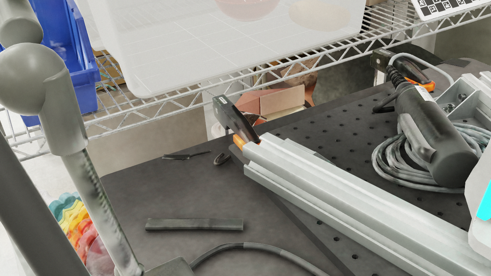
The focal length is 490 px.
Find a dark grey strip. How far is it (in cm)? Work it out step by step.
Position in the image: (206, 225)
Opposite edges: (145, 224), (243, 224)
Span in pixels = 243 - 145 = 98 px
Physical span ≈ 9.6 cm
Distance = focal length · physical span / span in pixels = 490 · 9.6 / 98 = 48.0 cm
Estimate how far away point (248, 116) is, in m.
1.38
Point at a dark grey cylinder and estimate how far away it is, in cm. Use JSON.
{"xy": [438, 142], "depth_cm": 47.2}
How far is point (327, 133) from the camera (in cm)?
59.2
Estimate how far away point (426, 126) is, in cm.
50.1
